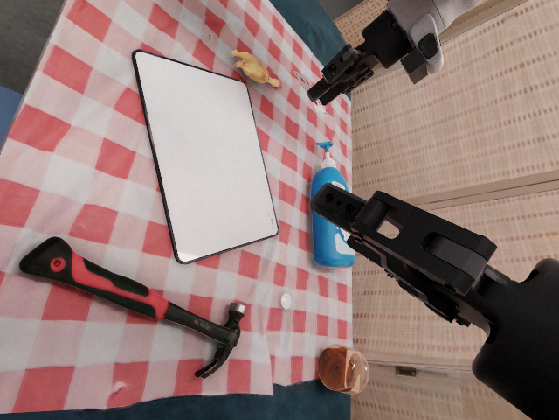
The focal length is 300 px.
**Question:** hey which is further back, the yellow rubber chicken at (x=253, y=66) or the whiteboard at (x=207, y=187)
Options: the whiteboard | the yellow rubber chicken
**Answer:** the yellow rubber chicken

**Question:** Which is closer to the camera if you compare the spot at pixel (x=246, y=76) and the spot at pixel (x=100, y=181)?
Options: the spot at pixel (x=246, y=76) | the spot at pixel (x=100, y=181)
**Answer:** the spot at pixel (x=100, y=181)

**Question:** How far are the spot at pixel (x=1, y=191) and the transparent round container at (x=334, y=362) from each other?
Options: 27cm | 12cm | 57cm | 122cm
**Answer:** 57cm

**Question:** What's the camera depth reading for the transparent round container at (x=334, y=362)?
Options: 58cm | 27cm
**Answer:** 58cm

**Question:** Less than 20cm from the camera: is that where the spot at pixel (x=370, y=220) is?
Options: Yes | No
**Answer:** Yes

